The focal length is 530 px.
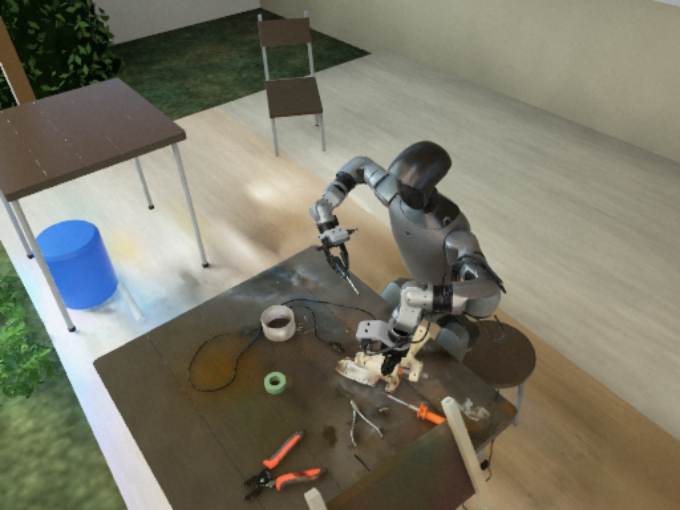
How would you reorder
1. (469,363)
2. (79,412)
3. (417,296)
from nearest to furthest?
1. (417,296)
2. (469,363)
3. (79,412)

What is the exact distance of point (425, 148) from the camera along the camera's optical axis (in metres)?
1.18

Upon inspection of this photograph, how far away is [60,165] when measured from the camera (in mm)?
2129

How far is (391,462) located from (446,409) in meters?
0.15

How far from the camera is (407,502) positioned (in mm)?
1038

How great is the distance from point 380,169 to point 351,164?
0.12 m

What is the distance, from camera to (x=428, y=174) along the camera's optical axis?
116.8 centimetres

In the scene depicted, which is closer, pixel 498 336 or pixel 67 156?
pixel 498 336

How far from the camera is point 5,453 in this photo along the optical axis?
2172mm

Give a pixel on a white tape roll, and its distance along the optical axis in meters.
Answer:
[266,316], 1.444 meters

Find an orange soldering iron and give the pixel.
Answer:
(438,420)

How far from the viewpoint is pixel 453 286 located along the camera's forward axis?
3.587 ft

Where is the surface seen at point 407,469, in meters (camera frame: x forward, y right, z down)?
(1.040, 0.131, 0.418)

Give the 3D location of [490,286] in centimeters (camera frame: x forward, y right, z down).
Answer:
(109.5, 30.9, 6.4)

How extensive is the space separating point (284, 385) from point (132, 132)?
1541 millimetres

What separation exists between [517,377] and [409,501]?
0.82 m

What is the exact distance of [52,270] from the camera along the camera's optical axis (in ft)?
7.98

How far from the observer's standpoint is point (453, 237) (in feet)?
4.11
